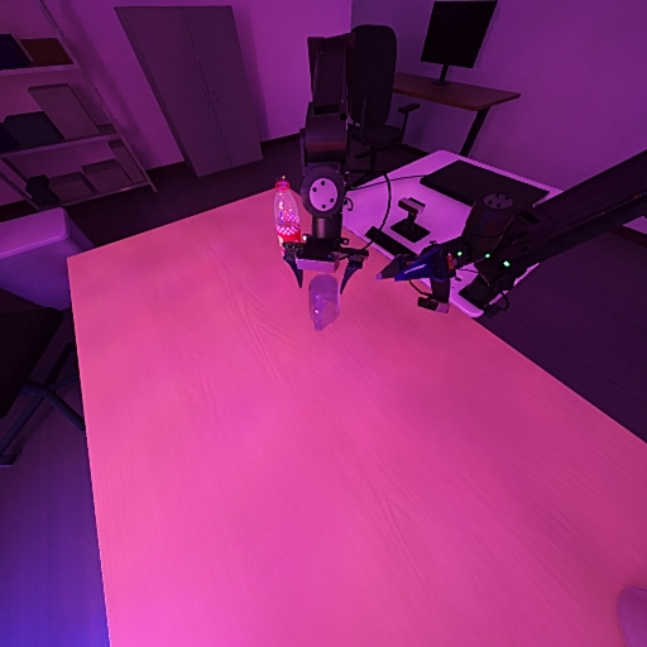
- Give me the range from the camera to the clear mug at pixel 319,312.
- Roughly 43.7 cm from the viewpoint.
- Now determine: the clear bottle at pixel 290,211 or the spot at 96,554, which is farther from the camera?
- That's the spot at 96,554.
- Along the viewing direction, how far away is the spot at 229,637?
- 26.1 cm, roughly.
